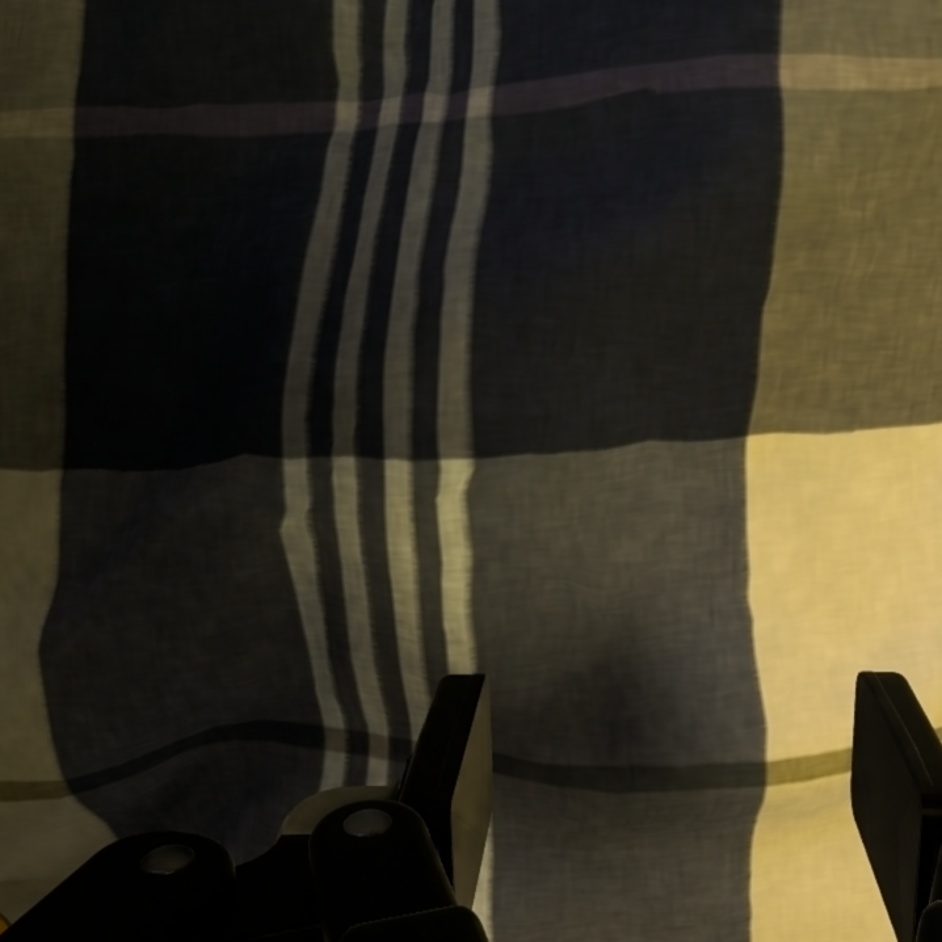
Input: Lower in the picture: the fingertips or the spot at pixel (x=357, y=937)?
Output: The spot at pixel (x=357, y=937)
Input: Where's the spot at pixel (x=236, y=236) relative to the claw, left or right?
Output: Left
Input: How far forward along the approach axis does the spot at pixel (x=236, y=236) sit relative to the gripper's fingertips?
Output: 107 mm
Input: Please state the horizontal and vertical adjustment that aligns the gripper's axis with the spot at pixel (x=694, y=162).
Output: Right: 8 mm / up: 78 mm
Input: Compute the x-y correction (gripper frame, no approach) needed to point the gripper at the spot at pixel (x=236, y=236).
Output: Left: 91 mm / up: 62 mm
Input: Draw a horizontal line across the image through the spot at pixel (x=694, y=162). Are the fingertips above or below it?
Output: Below
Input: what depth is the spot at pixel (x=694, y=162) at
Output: 235 mm
